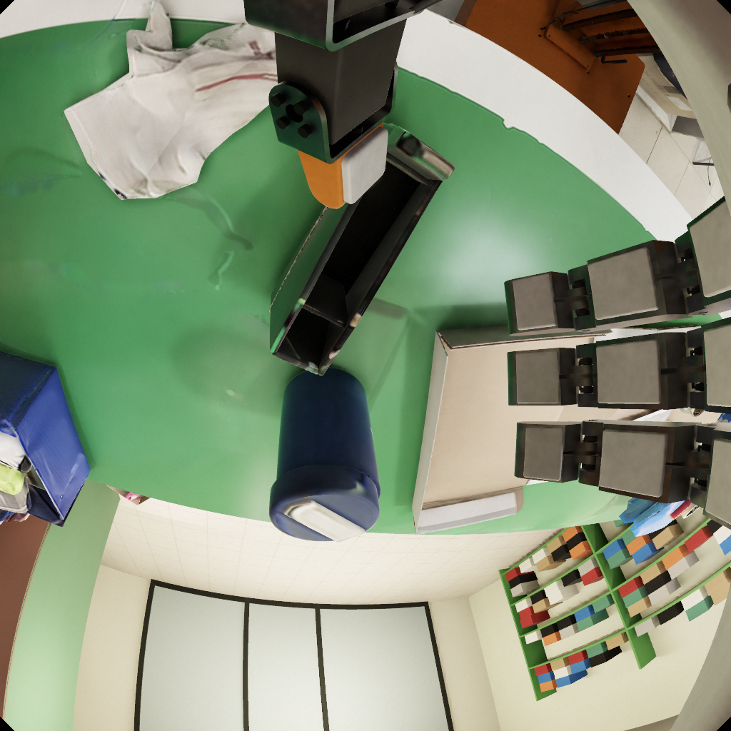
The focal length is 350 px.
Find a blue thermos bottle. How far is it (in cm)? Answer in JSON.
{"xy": [343, 432], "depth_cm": 26.5}
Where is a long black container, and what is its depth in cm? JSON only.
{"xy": [365, 232], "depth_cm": 24.8}
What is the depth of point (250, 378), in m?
0.331
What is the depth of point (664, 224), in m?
0.264
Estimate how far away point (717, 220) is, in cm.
6.3
